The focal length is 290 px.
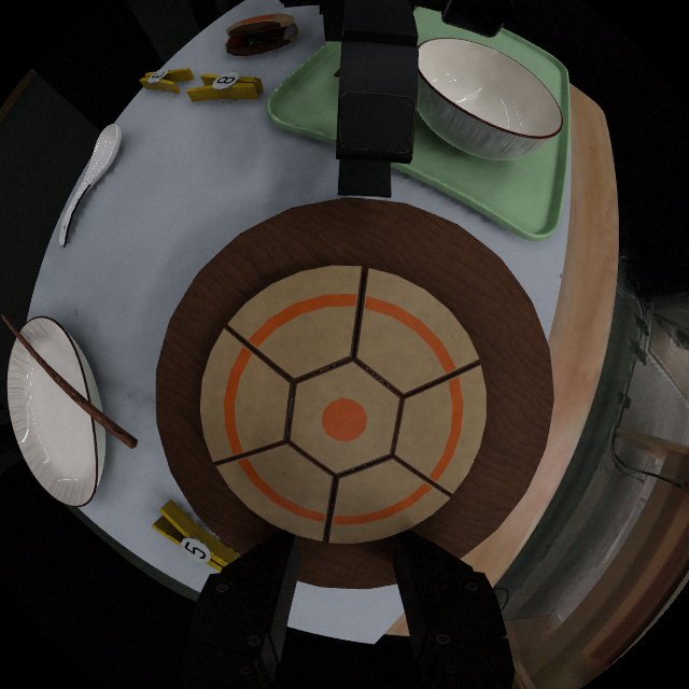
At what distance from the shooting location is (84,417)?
0.175 m

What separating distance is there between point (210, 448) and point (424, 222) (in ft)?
0.467

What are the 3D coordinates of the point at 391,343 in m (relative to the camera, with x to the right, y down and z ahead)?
(0.019, 0.000, 0.114)

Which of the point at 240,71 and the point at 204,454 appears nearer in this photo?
the point at 204,454

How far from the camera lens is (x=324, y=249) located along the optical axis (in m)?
0.123

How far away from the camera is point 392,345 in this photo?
0.114 meters

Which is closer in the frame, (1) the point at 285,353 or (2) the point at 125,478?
(1) the point at 285,353

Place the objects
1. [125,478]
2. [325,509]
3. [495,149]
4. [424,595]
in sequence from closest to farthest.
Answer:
[424,595]
[325,509]
[495,149]
[125,478]

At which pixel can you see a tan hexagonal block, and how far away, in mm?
[332, 421], 113 mm

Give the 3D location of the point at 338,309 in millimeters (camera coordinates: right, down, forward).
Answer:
(-2, -14, 114)

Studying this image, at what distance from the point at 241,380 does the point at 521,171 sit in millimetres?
264

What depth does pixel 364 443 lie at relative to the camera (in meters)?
0.113

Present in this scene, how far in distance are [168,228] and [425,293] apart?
19.9cm

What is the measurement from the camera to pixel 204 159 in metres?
0.185

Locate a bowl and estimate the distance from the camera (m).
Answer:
(462,75), 0.155 m

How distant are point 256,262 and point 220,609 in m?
0.141

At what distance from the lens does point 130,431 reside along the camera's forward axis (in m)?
0.183

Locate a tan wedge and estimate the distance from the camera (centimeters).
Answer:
(305, 488), 11.3 centimeters

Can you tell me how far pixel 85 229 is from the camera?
0.604ft

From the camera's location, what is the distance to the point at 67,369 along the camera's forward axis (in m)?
0.176
